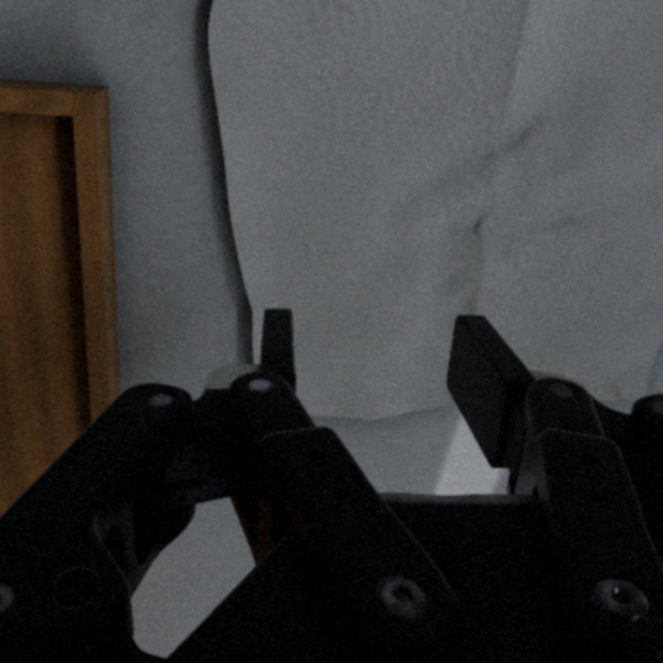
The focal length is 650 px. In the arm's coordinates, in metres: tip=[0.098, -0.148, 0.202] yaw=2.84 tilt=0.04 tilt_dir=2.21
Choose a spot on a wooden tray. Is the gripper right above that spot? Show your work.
Wooden tray: at (91, 233)
Spot straight below the gripper: (325, 224)
Error right in the picture ≈ -0.090 m
Error up in the picture ≈ 0.000 m
Picture right, in the arm's axes = (cos(yaw), sin(yaw)) = (cos(2.84), sin(2.84)) = (-0.955, 0.297)
Picture up, in the arm's axes = (-sin(yaw), cos(yaw)) = (-0.297, -0.955)
Move = error right · picture right + error up · picture up = -0.090 · (-0.955, 0.297) + 0.000 · (-0.297, -0.955) = (0.086, -0.027) m
New position = tip + move = (0.098, -0.148) + (0.086, -0.027) = (0.184, -0.175) m
Distance to move = √(0.086² + (-0.027)²) = 0.090 m
Lined up (within 0.02 m)? 0.090 ≥ 0.02, so no
